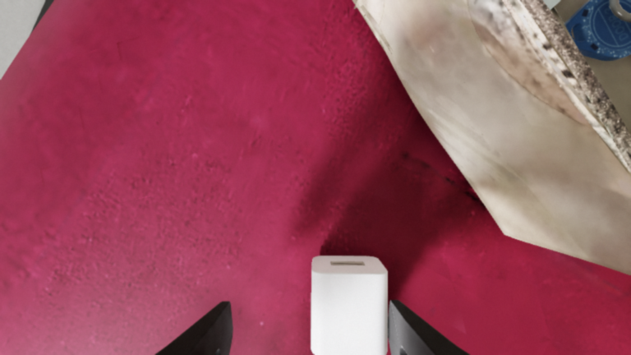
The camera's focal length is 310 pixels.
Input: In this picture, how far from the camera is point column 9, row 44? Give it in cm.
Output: 38.9 cm
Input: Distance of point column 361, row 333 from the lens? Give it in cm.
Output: 10.5 cm
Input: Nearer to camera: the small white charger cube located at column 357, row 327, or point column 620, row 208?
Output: point column 620, row 208
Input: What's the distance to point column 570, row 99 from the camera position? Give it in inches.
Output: 2.5 in
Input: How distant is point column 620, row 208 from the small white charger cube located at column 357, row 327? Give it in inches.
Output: 3.1 in
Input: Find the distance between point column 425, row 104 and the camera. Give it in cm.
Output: 12.1 cm
